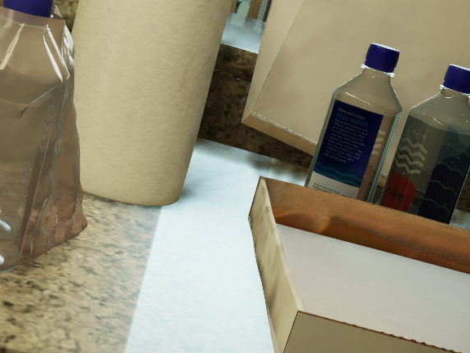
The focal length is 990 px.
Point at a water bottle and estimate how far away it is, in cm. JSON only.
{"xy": [358, 131], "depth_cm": 92.8}
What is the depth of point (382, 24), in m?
1.01
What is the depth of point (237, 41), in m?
1.24
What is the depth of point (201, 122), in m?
1.19
